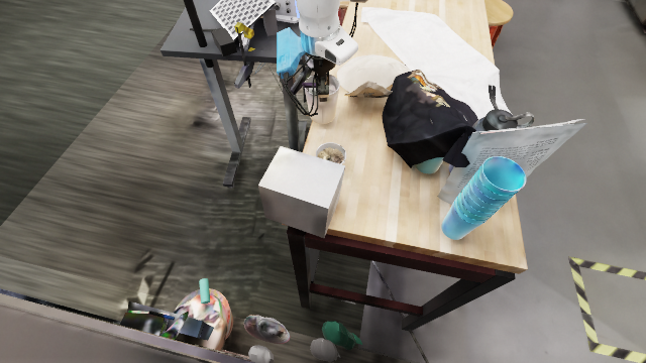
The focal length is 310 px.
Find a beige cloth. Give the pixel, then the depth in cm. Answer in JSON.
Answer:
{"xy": [358, 74], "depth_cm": 99.8}

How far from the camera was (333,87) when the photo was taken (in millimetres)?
884

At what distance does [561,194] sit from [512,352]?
111.4 centimetres

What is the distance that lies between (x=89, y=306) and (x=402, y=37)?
6.556ft

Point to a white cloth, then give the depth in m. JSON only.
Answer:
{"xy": [464, 77], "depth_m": 1.051}

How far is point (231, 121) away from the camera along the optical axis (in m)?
1.815

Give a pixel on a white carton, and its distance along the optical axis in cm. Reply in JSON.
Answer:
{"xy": [306, 179], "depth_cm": 65.8}

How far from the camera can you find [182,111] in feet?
7.721

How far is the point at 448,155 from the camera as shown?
2.239 feet

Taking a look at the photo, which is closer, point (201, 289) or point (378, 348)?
point (201, 289)

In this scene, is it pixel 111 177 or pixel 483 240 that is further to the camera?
pixel 111 177

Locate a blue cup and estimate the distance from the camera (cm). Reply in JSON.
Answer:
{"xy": [498, 176], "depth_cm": 61.6}

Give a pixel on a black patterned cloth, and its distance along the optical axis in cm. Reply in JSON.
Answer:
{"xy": [399, 109], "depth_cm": 89.7}

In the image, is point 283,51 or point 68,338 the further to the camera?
point 283,51

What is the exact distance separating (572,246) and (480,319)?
2.545ft

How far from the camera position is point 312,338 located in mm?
1539

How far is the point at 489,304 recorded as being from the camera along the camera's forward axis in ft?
5.388

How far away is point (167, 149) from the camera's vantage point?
7.067 feet

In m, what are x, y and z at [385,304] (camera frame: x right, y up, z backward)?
(0.259, -0.512, -1.278)

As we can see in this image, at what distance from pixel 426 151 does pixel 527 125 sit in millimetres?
222

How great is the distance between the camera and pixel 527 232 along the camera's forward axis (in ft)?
6.131

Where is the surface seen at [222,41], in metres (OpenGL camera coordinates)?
(-0.356, 0.496, -1.085)
